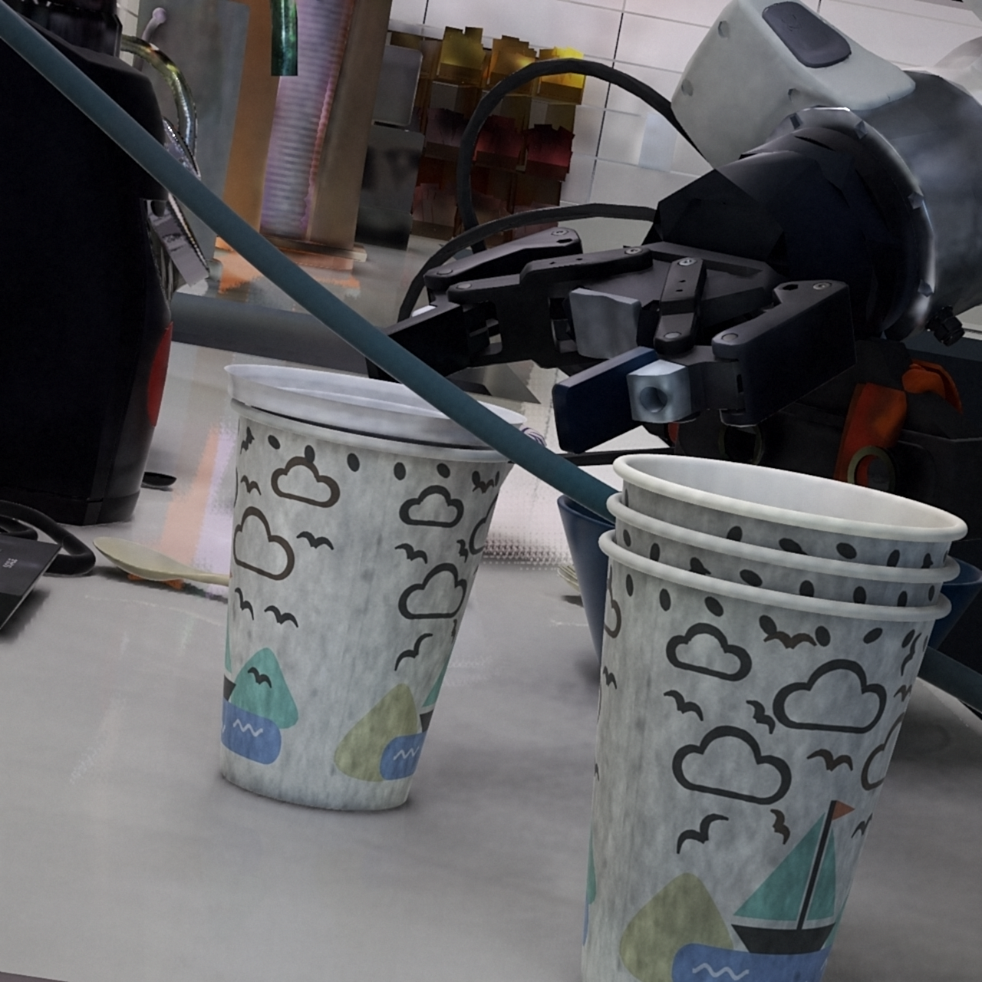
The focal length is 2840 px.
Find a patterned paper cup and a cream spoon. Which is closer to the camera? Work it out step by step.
Patterned paper cup: at (306, 594), depth ≈ 83.5 cm
Cream spoon: at (157, 568), depth ≈ 119.6 cm
Comparison: 83.5 < 119.6
Closer: patterned paper cup
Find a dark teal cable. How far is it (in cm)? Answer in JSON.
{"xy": [113, 118], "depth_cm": 83.2}
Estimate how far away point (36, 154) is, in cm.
126.0
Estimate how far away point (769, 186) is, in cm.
92.4
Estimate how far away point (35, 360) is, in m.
1.27
